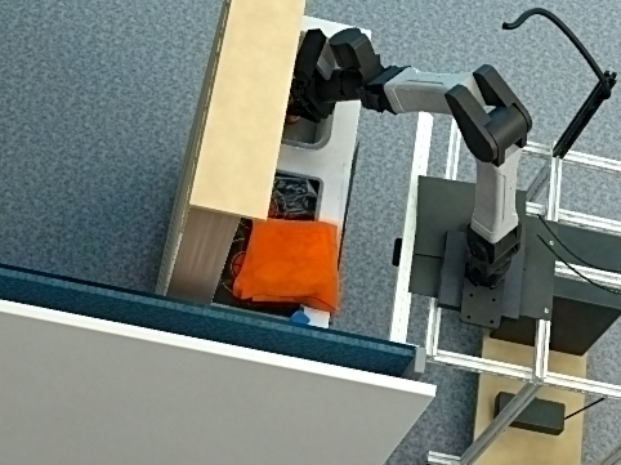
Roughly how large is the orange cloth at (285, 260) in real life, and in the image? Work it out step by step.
Physical span ≈ 15.6 cm
Edge pixels: (244, 254), (337, 269)
Apparent span = sqrt((337 - 244)^2 + (269 - 254)^2) = 94 px
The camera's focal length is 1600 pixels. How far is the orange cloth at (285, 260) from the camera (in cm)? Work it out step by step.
Depth = focal length * physical span / apparent span = 1600 * 15.6 / 94 = 265.5 cm
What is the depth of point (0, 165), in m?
3.333
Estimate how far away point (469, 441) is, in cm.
327.8
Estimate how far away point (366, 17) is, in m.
3.724
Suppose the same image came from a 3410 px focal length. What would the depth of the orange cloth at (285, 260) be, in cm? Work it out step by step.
Depth = focal length * physical span / apparent span = 3410 * 15.6 / 94 = 565.9 cm
